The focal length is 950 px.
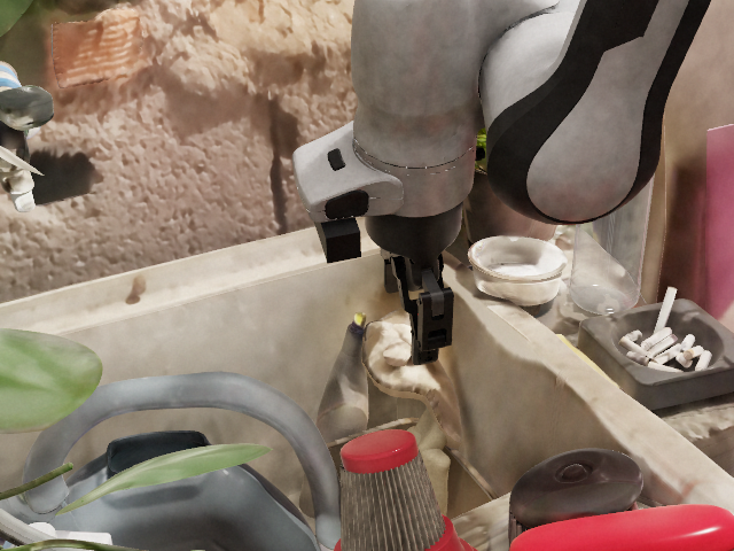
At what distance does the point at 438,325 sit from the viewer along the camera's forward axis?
2.379ft

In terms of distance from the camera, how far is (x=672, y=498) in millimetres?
599

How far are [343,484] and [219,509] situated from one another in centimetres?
17.7

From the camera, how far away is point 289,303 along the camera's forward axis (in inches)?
33.68

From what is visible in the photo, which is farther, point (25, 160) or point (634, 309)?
point (634, 309)

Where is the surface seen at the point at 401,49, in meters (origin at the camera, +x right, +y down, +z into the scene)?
(0.021, -0.137, 0.581)

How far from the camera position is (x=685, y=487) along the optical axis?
23.09 inches

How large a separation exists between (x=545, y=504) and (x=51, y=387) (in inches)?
12.14

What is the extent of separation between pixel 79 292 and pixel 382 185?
288 millimetres

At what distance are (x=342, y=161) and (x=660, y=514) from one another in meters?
0.31

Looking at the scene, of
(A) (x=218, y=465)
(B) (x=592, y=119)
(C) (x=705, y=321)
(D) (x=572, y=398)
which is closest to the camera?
(A) (x=218, y=465)

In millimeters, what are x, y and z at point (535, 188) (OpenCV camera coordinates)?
(97, -50, 549)

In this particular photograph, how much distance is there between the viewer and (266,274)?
0.84 metres

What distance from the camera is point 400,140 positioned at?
0.63m

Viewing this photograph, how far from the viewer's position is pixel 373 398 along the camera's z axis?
95.0 centimetres

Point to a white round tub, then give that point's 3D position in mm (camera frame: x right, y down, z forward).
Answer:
(528, 272), at (137, -2, 810)

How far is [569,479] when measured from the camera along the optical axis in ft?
1.97

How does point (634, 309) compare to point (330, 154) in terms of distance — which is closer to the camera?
point (330, 154)
